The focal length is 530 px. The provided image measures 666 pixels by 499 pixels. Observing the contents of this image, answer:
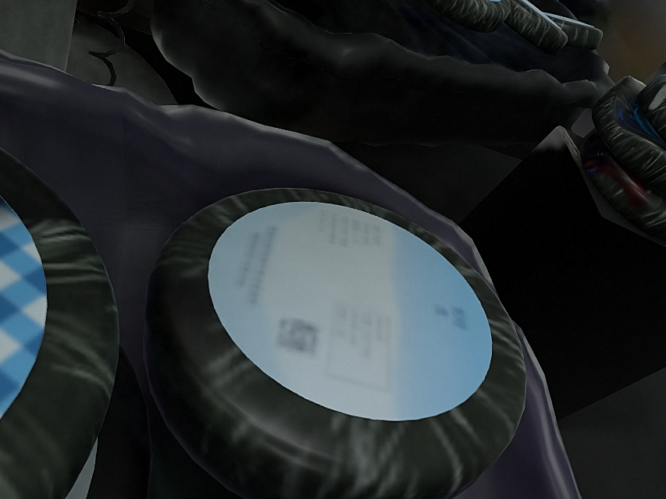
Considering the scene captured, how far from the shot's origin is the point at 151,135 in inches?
12.89

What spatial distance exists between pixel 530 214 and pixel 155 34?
0.626 m

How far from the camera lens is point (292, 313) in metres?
0.241

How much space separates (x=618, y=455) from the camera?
127.9cm

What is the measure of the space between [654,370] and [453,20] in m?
0.752

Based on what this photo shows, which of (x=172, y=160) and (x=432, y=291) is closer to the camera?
(x=432, y=291)

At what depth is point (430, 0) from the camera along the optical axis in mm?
892

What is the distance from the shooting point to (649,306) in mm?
839

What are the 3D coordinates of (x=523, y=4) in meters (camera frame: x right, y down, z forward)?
(0.377, -0.486, 1.039)

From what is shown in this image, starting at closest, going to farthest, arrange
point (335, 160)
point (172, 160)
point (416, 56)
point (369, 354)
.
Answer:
point (369, 354) < point (172, 160) < point (335, 160) < point (416, 56)

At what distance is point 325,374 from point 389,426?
33 mm

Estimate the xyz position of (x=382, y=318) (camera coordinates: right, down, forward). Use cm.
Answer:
(2.4, 3.3, 25.6)

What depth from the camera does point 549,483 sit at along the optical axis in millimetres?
312

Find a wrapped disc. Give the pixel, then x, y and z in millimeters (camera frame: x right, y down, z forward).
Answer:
(391, 352), at (27, 47, 242)

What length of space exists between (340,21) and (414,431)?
864mm

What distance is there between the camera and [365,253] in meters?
0.292

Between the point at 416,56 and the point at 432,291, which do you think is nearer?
the point at 432,291

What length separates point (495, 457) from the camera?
229mm
